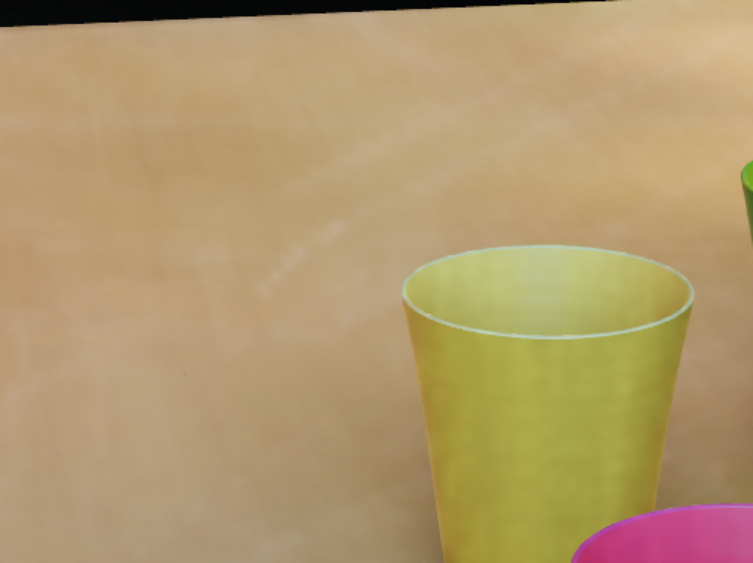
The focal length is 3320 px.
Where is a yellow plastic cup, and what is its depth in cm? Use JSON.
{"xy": [574, 377], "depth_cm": 84.4}
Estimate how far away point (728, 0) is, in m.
1.51
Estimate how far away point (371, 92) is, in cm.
138.2
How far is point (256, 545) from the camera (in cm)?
92.6
